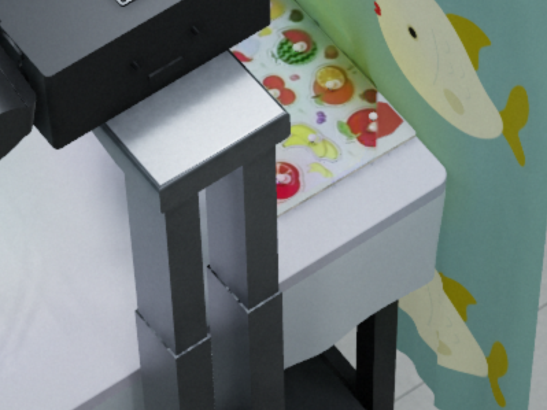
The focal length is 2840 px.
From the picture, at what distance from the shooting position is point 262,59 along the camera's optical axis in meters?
3.42

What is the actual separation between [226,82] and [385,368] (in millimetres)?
975

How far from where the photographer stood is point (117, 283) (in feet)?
10.64

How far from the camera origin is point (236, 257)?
2955 millimetres

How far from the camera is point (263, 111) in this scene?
9.050 feet

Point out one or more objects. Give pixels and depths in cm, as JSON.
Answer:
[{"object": "wooden fruit peg board", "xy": [348, 165], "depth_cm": 332.6}]

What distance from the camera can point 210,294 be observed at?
3085 millimetres

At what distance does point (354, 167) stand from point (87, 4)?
0.71 m

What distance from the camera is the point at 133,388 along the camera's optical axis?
3205 mm

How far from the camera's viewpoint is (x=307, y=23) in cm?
344.5

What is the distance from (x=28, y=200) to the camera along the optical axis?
331.1 centimetres

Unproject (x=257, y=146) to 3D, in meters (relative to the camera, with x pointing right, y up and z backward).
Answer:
(-0.016, 0.057, -2.763)

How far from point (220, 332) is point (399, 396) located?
0.93 meters

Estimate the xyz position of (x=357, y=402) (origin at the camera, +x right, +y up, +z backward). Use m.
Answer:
(0.110, -0.259, -3.729)
